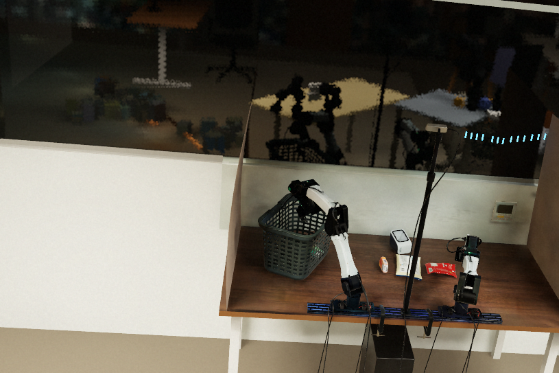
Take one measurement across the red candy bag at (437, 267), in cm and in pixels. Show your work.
Real size ≈ 15.7 cm
Endpoints: (426, 266), (455, 271)
Apparent size = sqrt((455 - 426)^2 + (271 - 266)^2) = 29 px
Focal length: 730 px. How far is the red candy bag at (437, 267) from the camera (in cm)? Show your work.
Depth = focal length * real size / apparent size = 730 * 15.7 / 29 = 395.2 cm
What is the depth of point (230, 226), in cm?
314.9
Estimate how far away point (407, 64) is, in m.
3.716
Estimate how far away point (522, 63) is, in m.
3.755
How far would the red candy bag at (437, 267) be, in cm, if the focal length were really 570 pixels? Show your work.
Depth = focal length * real size / apparent size = 570 * 15.7 / 29 = 308.6 cm
